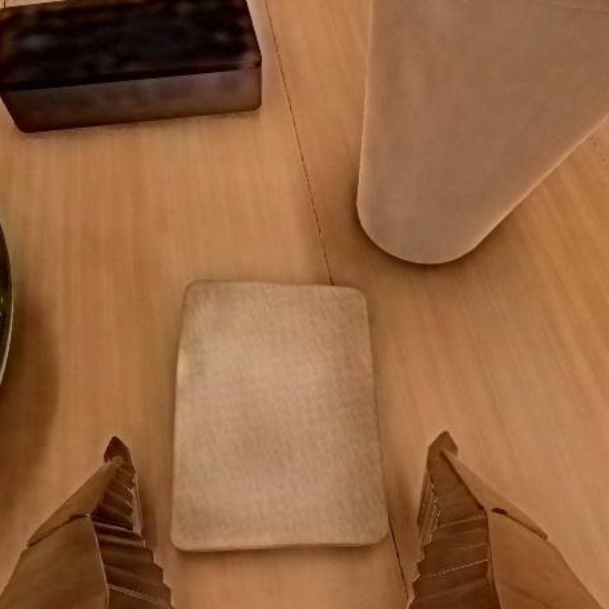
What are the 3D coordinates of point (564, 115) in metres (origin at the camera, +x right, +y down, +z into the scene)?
(0.070, -0.048, 0.144)

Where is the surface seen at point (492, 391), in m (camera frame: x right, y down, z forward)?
(0.076, 0.040, 0.192)

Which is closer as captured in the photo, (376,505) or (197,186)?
(376,505)

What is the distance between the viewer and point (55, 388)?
0.571 feet

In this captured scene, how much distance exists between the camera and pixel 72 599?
0.200 feet

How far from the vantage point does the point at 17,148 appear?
0.786ft

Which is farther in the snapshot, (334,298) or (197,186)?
(197,186)

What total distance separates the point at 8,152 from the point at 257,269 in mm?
146

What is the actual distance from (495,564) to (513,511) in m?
0.04

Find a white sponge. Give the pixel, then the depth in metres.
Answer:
[259,378], 0.159 metres

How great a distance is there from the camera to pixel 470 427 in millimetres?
183

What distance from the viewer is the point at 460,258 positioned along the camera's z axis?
0.23 meters

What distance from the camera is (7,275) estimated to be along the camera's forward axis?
139 mm

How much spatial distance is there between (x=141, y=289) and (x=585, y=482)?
19.7 cm

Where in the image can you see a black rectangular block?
(153,61)

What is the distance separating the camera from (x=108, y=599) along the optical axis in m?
0.06

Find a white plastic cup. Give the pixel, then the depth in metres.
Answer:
[525, 19], 0.120 metres

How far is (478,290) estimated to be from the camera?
0.716 ft

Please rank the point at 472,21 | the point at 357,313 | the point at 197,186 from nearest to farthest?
the point at 472,21
the point at 357,313
the point at 197,186

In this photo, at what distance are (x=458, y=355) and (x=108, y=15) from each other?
0.793ft
